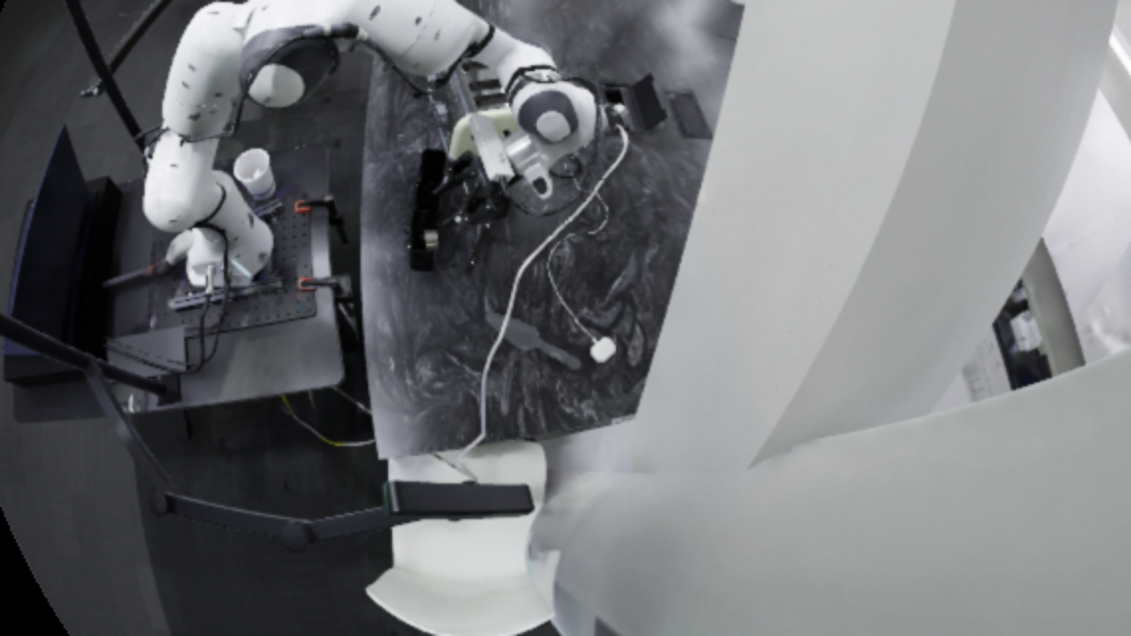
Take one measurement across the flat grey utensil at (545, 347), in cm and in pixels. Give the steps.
Physical size ≈ 18.6 cm
Opposite edges: (505, 327), (580, 364)
Size in the image = √((580 − 505)² + (364 − 327)²) = 84 px
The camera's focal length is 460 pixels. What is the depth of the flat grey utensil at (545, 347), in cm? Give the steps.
Depth = focal length × physical size / size in the image = 460 × 18.6 / 84 = 101.9 cm
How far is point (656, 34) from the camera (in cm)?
166.9
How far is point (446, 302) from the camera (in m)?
0.958
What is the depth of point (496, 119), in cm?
102.2
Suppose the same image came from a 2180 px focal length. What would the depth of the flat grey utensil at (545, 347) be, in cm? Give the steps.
Depth = focal length × physical size / size in the image = 2180 × 18.6 / 84 = 482.7 cm
